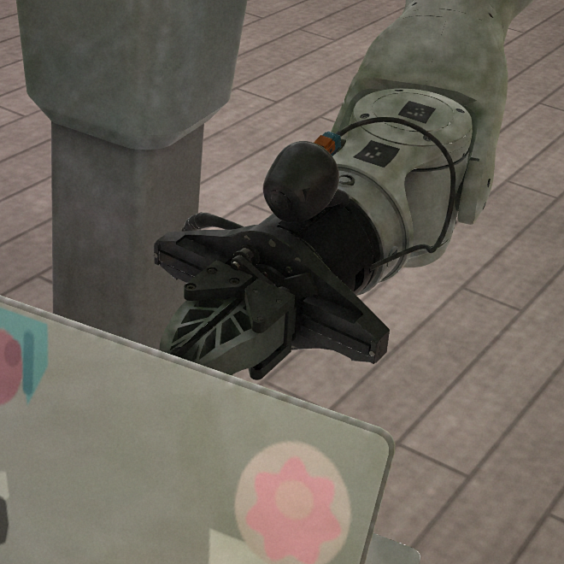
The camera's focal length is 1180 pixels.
**Looking at this photo, what's the depth of point [38, 495]? Round it. Say it as you would aloud.**
twenty-four inches

**Give me the depth of point [388, 173]. Round it. Say it as you would aloud.**
twenty-eight inches

**what depth is point [34, 437] at
Round it. Say it as you would aloud.**
twenty-four inches

**i need the depth for point [163, 287]
Round it. Say it as you would aloud.**
forty-one inches

**Can you tell how far point [294, 329] is from the camera? Round it. Say it as you would aloud.**
twenty-five inches

**Camera distance of point [264, 399]? Round it. Say it as you would aloud.**
twenty-two inches

